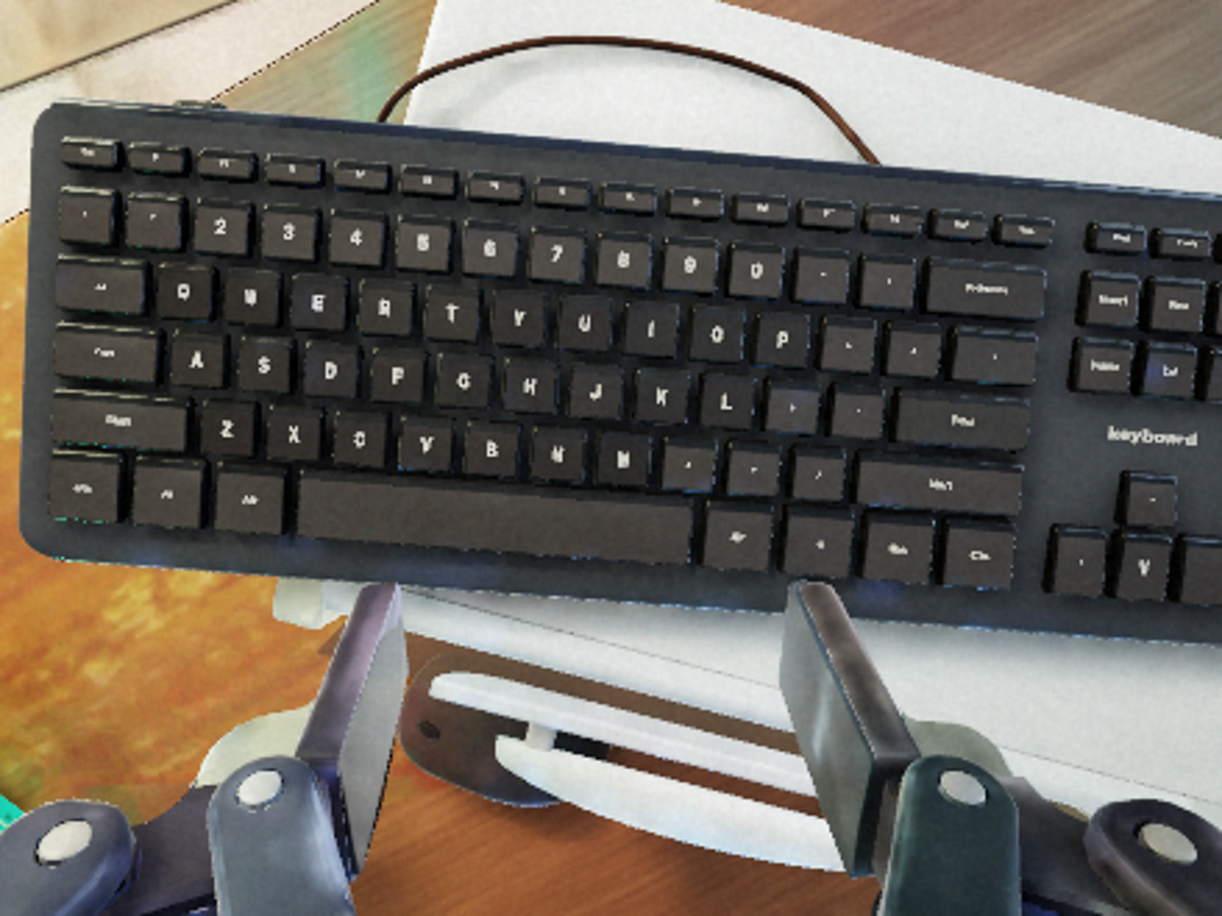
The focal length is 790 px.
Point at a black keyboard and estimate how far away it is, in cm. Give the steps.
Pixel: (1028, 474)
Endpoints: (724, 609), (758, 153)
Size in pixels = √((758 − 724)² + (609 − 153)²) = 457 px
Real size ≈ 13.5 cm
Distance = focal length × real size / size in pixels = 790 × 13.5 / 457 = 23.3 cm
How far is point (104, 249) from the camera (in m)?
0.230
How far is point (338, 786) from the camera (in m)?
0.097
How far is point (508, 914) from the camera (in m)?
0.450
